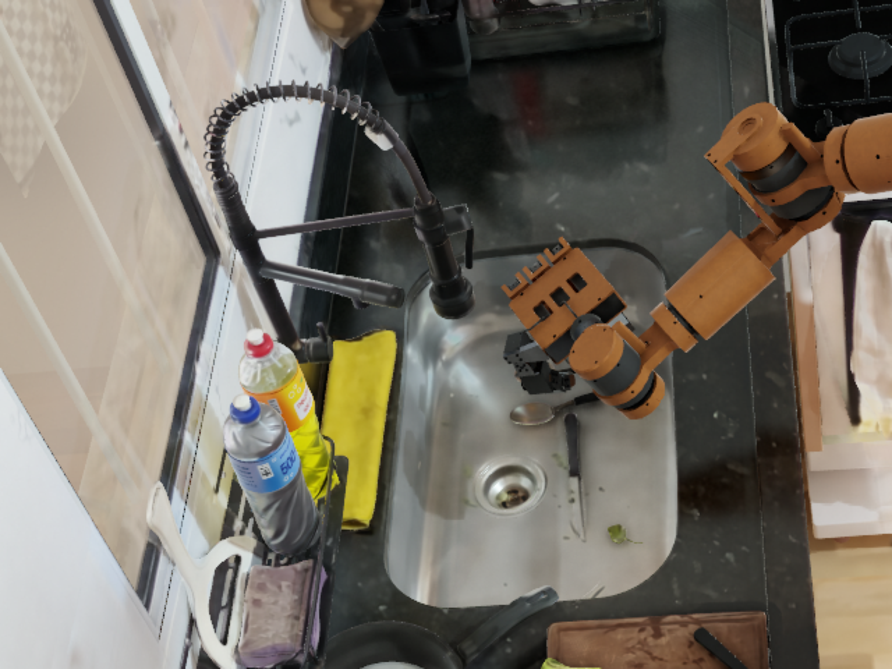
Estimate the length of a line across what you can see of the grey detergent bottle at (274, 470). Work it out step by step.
True size ≈ 6.6 cm
Endpoints: (241, 485), (300, 460)
Size in the image = sqrt((300 - 241)^2 + (485 - 460)^2) = 64 px
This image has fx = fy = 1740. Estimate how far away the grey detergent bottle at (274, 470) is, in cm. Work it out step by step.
Depth = focal length * true size / size in the image = 1740 * 6.6 / 64 = 179.4 cm
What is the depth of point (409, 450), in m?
2.24
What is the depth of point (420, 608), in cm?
200.8
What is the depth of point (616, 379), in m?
1.97
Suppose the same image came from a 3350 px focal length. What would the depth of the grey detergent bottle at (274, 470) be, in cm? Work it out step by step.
Depth = focal length * true size / size in the image = 3350 * 6.6 / 64 = 345.5 cm
